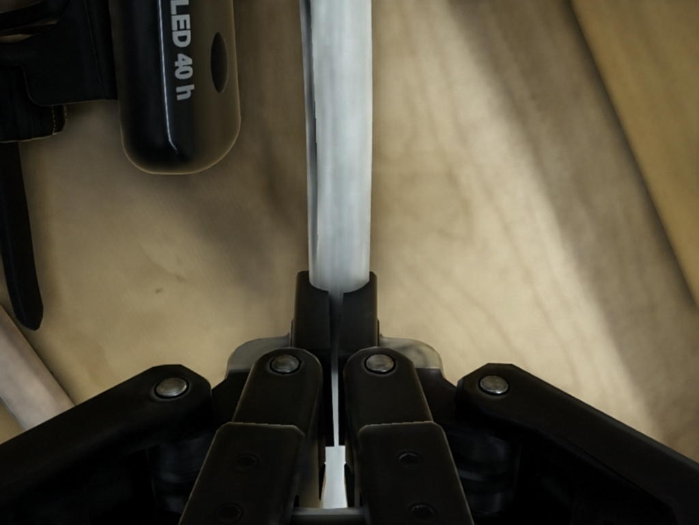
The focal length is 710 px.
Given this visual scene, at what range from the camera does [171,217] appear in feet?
0.59

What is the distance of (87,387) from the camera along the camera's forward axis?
19.8 centimetres

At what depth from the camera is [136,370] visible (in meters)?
0.20

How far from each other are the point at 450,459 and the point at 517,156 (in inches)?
3.98

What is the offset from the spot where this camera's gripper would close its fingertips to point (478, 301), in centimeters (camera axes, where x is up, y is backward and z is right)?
(0.0, -2.4, 3.7)

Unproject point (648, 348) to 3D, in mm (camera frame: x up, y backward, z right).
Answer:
(-24, -194, 82)

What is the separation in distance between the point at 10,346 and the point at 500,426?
5.27 inches

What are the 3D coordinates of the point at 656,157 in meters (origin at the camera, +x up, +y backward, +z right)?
(0.023, -0.155, 0.067)

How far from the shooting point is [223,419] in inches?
4.46

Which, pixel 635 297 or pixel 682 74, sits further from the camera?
pixel 635 297

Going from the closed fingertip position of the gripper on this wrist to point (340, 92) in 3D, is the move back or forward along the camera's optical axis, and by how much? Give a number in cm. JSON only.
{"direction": "back", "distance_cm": 3.4}

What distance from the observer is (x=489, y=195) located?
17.7cm

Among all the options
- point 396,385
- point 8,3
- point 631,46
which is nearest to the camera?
point 396,385

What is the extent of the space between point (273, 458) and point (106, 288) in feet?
0.37

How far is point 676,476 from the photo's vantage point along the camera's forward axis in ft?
0.30

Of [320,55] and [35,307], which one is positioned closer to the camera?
[320,55]

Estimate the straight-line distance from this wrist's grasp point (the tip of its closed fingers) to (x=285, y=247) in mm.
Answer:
26

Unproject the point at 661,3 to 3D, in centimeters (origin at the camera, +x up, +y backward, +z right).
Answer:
(4.0, -11.0, 4.9)

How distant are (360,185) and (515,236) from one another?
2.29 inches

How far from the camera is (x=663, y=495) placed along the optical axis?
0.294 ft

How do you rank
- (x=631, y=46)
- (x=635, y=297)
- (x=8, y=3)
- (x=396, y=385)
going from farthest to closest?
(x=635, y=297), (x=8, y=3), (x=631, y=46), (x=396, y=385)

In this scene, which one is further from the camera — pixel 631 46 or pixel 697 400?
pixel 697 400

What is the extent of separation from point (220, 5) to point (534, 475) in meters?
0.11

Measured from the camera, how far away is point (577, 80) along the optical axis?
0.544ft

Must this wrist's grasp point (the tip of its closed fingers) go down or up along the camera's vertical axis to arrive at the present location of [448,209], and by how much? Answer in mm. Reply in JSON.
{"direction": "up", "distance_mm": 24}

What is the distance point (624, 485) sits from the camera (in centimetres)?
9.3

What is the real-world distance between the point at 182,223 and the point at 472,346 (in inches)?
3.31
